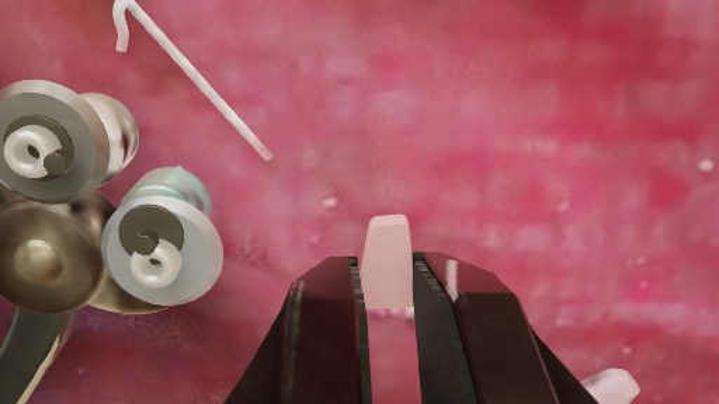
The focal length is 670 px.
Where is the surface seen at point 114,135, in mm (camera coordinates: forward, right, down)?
(111, -41, -11)

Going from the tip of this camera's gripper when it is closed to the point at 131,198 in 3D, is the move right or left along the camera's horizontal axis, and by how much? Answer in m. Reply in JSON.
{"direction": "left", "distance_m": 0.044}

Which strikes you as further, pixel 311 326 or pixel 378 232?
pixel 378 232

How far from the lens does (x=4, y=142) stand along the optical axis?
0.106m

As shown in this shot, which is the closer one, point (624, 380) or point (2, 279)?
point (2, 279)

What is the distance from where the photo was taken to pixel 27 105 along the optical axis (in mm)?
105

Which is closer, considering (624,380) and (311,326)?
(311,326)

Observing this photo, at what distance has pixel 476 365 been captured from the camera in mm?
63

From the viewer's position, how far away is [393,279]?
10.3 centimetres

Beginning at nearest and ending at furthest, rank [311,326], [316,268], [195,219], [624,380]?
[311,326], [316,268], [195,219], [624,380]

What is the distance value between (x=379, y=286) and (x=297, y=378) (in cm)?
4.2

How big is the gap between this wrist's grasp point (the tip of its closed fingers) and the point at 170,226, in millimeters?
37

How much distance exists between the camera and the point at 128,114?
0.119 meters

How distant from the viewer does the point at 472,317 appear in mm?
70

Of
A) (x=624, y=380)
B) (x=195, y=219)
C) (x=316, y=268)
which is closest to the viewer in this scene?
(x=316, y=268)

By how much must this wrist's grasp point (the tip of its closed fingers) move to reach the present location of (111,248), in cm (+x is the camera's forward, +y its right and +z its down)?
(0.8, -4.7, -0.3)

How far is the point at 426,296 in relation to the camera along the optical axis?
8.7 cm

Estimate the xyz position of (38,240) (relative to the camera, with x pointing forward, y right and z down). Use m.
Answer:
(0.115, -0.056, 0.007)

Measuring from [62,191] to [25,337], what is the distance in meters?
0.033

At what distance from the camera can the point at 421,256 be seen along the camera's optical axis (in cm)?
10.1

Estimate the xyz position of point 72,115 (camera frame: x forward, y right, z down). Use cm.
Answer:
(10.6, -4.5, -1.4)

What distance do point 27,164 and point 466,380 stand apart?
7.8 cm

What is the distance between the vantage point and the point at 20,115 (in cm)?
10.5

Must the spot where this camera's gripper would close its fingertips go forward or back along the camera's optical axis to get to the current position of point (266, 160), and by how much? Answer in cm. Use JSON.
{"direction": "forward", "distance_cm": 1.9}

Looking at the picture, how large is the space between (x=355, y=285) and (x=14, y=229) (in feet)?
0.214
